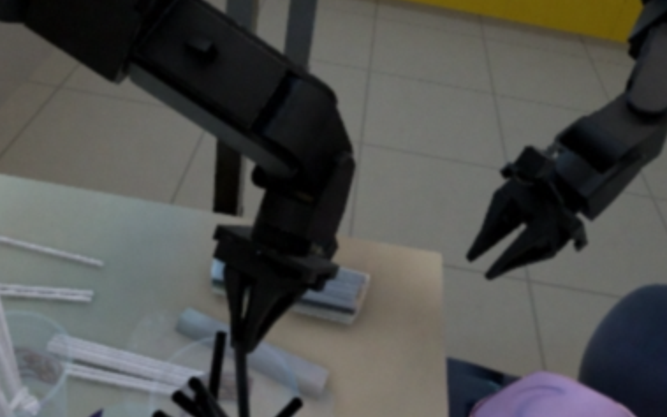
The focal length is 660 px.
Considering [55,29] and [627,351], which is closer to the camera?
[55,29]

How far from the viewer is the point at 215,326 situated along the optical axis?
2.868ft

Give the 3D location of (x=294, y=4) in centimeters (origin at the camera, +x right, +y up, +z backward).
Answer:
(-5.8, 30.5, -96.5)

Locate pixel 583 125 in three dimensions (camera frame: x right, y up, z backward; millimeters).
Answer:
(258, 86, -667)

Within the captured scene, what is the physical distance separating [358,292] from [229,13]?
460 millimetres

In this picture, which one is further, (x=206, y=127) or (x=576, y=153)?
(x=576, y=153)

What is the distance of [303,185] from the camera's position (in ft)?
1.834

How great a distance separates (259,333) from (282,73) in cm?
23.9

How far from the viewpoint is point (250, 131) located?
1.648 feet

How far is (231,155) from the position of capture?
3.793 ft

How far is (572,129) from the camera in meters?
0.680

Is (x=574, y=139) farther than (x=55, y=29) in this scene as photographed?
Yes

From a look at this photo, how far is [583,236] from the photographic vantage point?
65.2 cm

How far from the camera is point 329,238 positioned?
1.936ft

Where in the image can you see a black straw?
[240,377]

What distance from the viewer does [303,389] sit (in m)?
0.836

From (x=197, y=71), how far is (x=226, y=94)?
27mm

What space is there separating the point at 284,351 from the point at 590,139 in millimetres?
463
